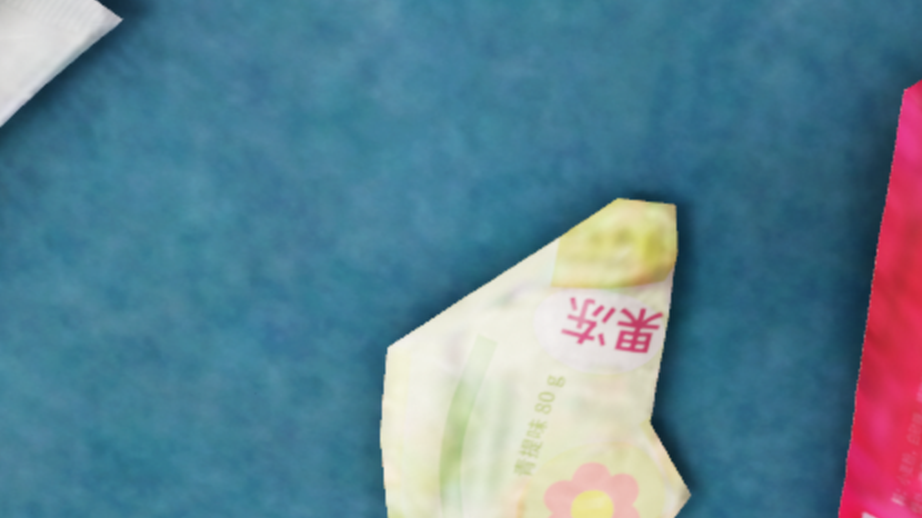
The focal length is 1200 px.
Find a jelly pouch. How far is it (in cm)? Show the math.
Position in the image: (575, 353)
Edge pixels: (383, 398), (656, 384)
Span in pixels = √((656 − 383)² + (398 − 384)²) = 273 px
Physical span ≈ 7.7 cm
Depth = focal length × physical span / span in pixels = 1200 × 7.7 / 273 = 33.8 cm
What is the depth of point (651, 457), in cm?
34.5
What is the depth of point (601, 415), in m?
0.338
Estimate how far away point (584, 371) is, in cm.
33.3
